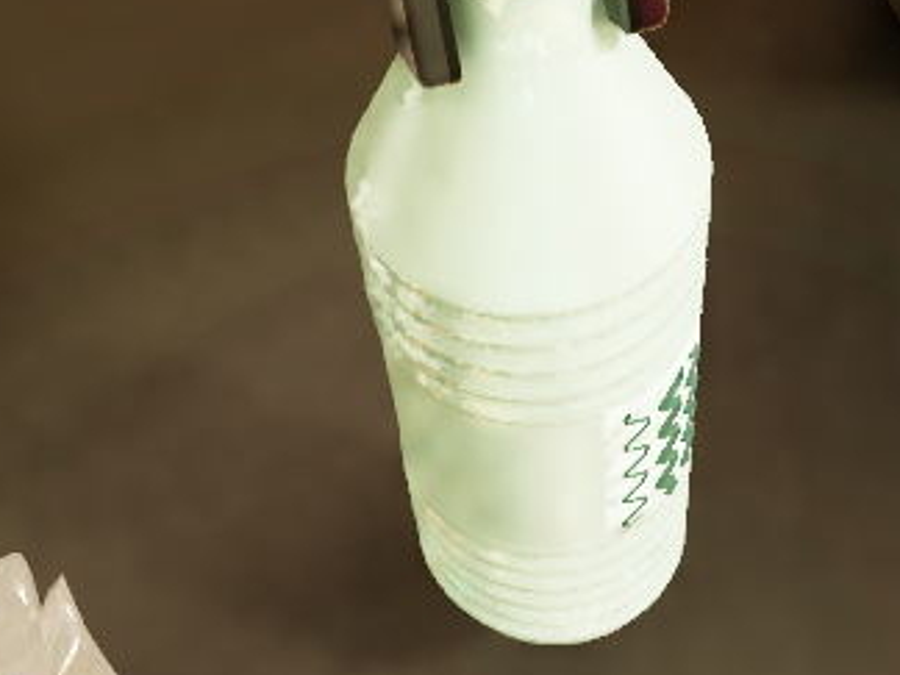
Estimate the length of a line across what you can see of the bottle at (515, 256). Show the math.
Physical span ≈ 6.0 cm
Edge pixels: (361, 256), (704, 256)
Span in the image = 704 - 361 = 343 px
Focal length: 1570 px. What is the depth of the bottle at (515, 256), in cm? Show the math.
Distance = focal length · physical span / span in the image = 1570 · 6.0 / 343 = 27.5 cm
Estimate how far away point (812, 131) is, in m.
0.53
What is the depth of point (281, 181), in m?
0.55
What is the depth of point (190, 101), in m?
0.58
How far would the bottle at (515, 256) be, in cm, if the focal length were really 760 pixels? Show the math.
Distance = focal length · physical span / span in the image = 760 · 6.0 / 343 = 13.3 cm
